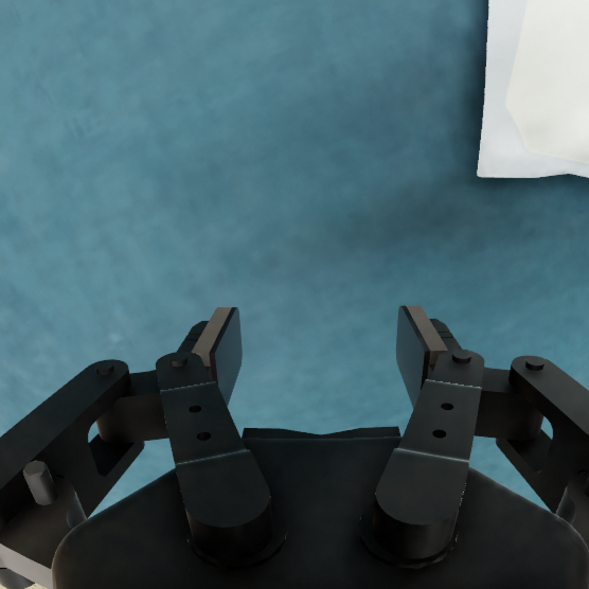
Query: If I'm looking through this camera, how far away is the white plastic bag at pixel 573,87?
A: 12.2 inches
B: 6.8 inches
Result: B: 6.8 inches
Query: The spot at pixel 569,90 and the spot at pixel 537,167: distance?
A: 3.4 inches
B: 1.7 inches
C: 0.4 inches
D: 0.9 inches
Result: B: 1.7 inches
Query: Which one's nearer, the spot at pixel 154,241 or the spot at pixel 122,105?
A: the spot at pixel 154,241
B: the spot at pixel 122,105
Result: B: the spot at pixel 122,105
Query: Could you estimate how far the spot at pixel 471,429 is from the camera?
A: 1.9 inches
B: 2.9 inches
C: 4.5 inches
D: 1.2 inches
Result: B: 2.9 inches
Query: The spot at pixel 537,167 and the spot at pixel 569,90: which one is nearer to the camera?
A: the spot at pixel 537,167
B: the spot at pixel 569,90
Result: B: the spot at pixel 569,90
